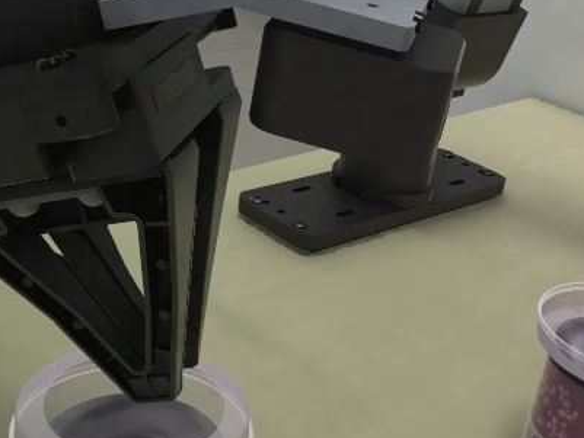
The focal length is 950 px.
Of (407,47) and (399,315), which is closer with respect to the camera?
(407,47)

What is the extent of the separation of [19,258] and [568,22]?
747 millimetres

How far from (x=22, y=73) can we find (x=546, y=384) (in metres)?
0.258

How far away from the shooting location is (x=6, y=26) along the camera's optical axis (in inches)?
8.40

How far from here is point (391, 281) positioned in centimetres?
54.4

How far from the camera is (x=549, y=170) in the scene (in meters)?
0.744

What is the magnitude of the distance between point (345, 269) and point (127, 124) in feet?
1.169

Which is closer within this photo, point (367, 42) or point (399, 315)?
point (367, 42)

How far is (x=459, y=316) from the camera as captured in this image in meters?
0.516

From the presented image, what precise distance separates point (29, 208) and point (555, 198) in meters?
0.527

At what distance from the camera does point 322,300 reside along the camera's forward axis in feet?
1.687

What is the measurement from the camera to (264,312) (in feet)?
1.626

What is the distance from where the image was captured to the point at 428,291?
0.538 m

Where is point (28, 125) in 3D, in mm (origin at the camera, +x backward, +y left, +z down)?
(-196, 53, -19)

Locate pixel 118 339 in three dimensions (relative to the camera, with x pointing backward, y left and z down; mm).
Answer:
(-263, 48, 34)

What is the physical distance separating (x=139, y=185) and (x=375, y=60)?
7.5cm

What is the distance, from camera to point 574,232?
641 mm

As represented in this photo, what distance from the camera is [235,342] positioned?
18.32 inches

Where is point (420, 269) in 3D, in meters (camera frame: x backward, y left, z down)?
(-0.561, -0.076, 0.030)

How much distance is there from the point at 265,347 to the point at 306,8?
0.291 m
